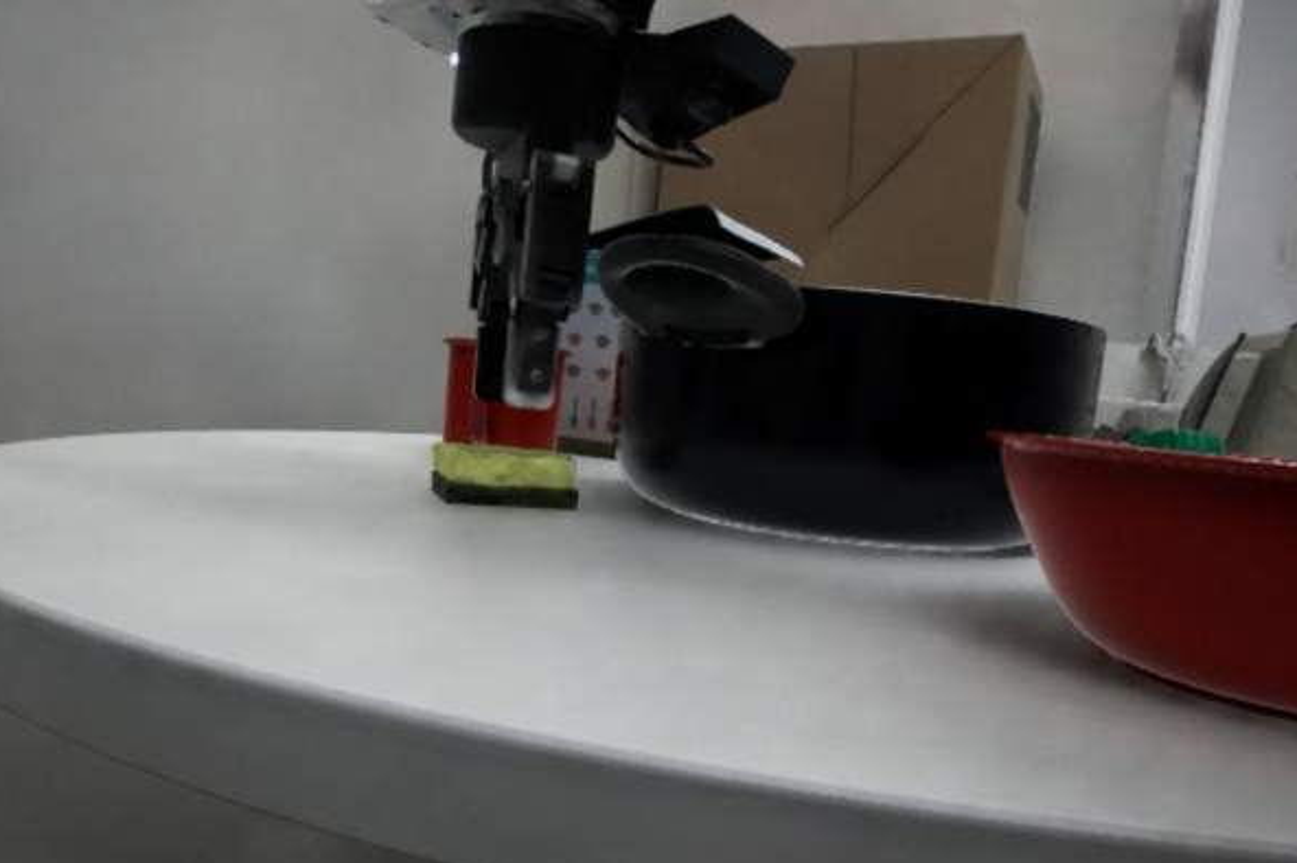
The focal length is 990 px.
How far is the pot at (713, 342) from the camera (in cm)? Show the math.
Real span ≈ 10.6 cm
Opposite edges: (804, 538), (857, 289)
Span in the image = sqrt((857 - 804)^2 + (538 - 289)^2) = 255 px
Depth = focal length * real span / span in the image = 990 * 10.6 / 255 = 41.2 cm
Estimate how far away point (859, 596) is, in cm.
31.1
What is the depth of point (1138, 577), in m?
0.217
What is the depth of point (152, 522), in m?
0.320
